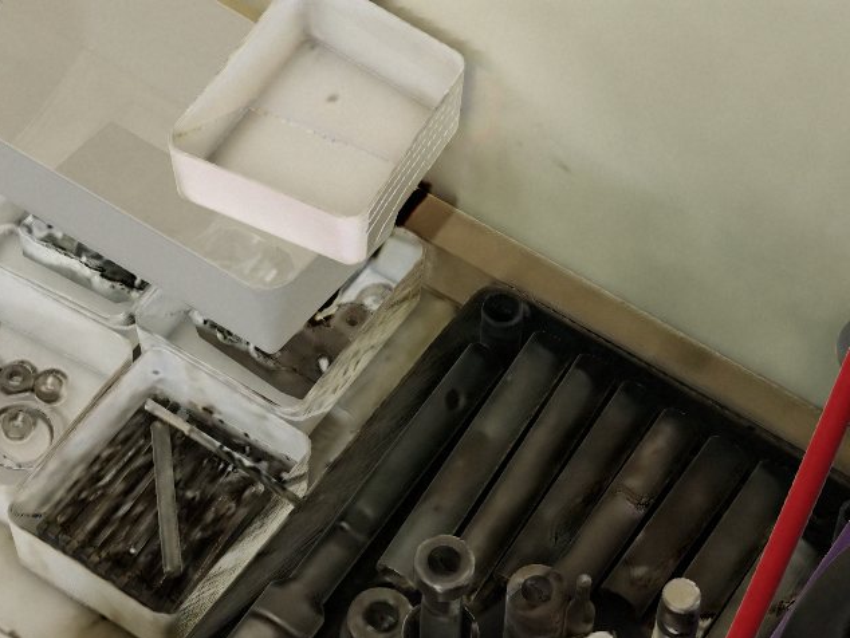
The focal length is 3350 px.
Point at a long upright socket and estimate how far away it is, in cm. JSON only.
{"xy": [448, 579], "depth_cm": 132.1}
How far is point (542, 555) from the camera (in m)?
1.440
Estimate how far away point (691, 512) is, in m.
1.440
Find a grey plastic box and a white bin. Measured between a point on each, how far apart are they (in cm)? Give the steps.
Grey plastic box: at (243, 315), depth ≈ 145.3 cm
White bin: at (346, 161), depth ≈ 143.7 cm
Gap across the image ≈ 7.9 cm
Depth gap = 145.3 − 143.7 = 1.6 cm
Total distance = √(gap across the image² + depth gap²) = √(7.9² + 1.6²) = 8.1 cm
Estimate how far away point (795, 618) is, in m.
1.243
